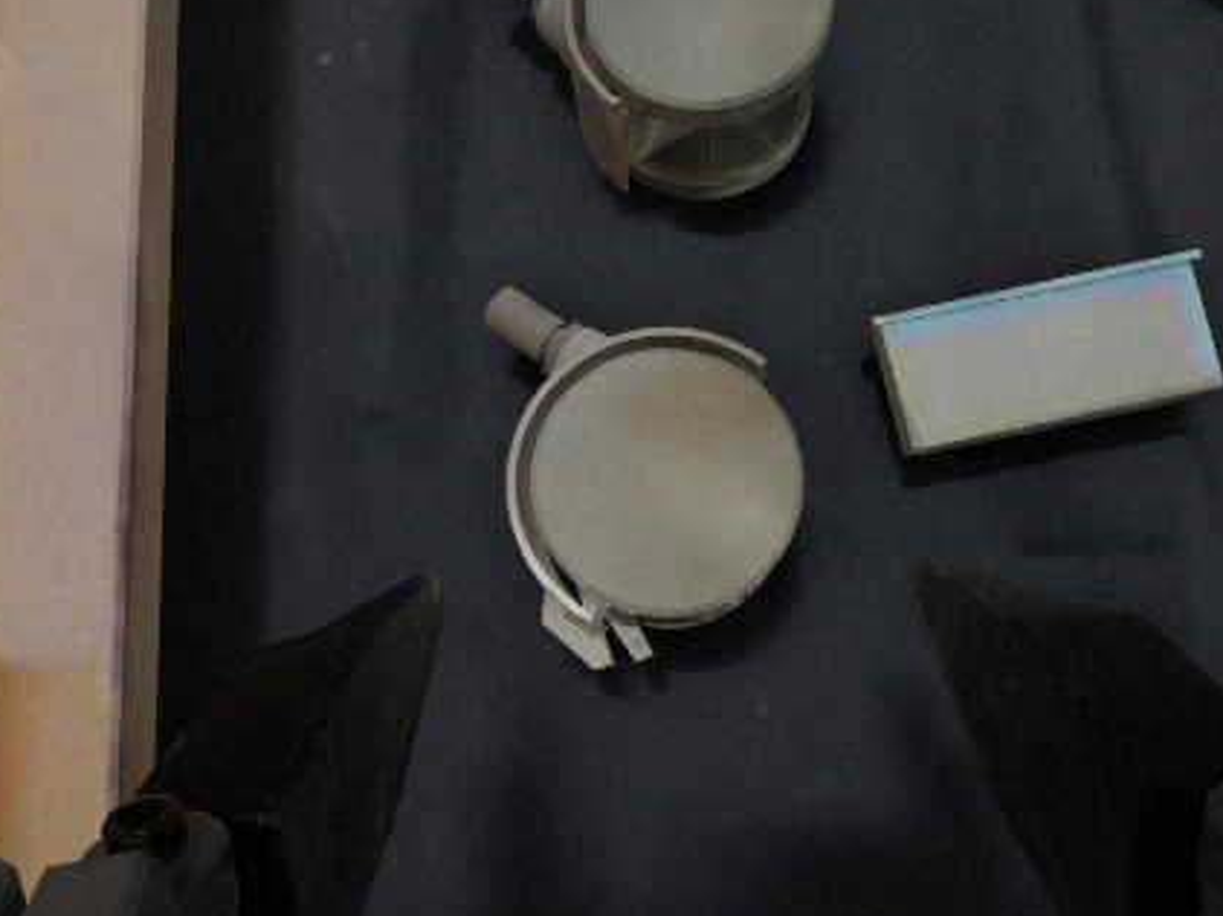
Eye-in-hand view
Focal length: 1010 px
More than 40 mm wide: is that true of the white block at <1114, 337>? Answer yes or no.
No.
Need to know how long the white block at <1114, 337> is before moving on. Use mm.
Around 55 mm.
What's the depth to the white block at <1114, 337> in mm?
Around 173 mm.
